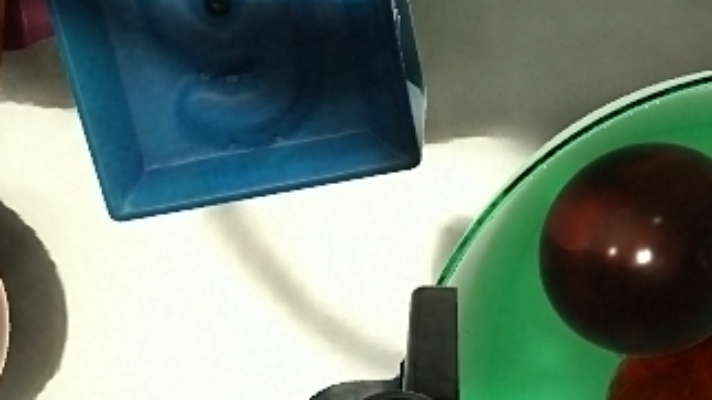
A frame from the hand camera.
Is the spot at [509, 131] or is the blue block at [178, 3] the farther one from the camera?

spot at [509, 131]

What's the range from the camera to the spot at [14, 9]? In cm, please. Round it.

24

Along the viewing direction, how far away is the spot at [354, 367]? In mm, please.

314

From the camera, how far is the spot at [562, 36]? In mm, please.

281

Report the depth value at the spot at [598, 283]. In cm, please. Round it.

25

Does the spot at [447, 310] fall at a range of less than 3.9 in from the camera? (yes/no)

no

